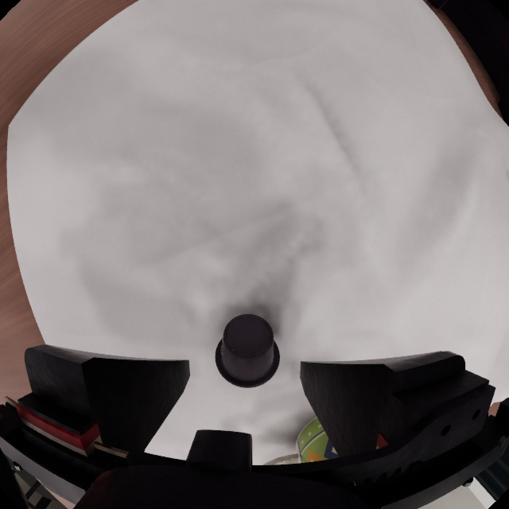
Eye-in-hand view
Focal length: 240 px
1. Give me the range from the camera to the spot at (246, 171).
Options: 63 millimeters | 299 millimeters | 137 millimeters | 650 millimeters
137 millimeters
2. How far is the spot at (248, 250) in front of your fingers, counting only the direction they point?
14 millimeters
3. From the tips of the fingers, how far is it to the spot at (199, 273)?
Options: 134 millimeters | 61 millimeters | 199 millimeters | 90 millimeters
61 millimeters
4. How far must I translate sideways so my jaws align with the spot at (248, 250)?
2 millimeters right
5. How far must I translate sideways so my jaws align with the spot at (246, 171)?
1 millimeter right
6. Please tell me if, in the camera image, the end effector must shift up or down to be aimed at the spot at (246, 171).
Options: down | up
up
7. how far is the spot at (248, 250) off the gripper line vertically in the hand cam
Options: 65 millimeters down | 65 millimeters up
65 millimeters up
